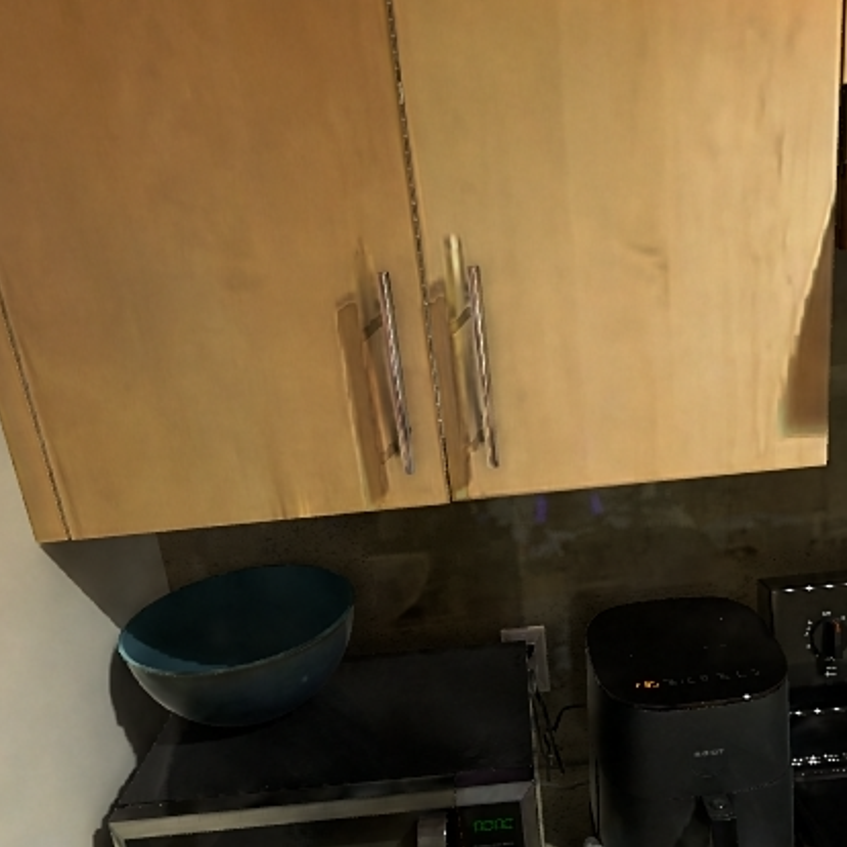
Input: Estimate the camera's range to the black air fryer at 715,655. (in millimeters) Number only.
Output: 1148
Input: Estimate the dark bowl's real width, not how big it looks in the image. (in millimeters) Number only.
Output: 261
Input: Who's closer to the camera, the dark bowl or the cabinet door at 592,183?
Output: cabinet door
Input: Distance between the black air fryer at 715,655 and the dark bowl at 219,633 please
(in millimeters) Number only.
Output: 697
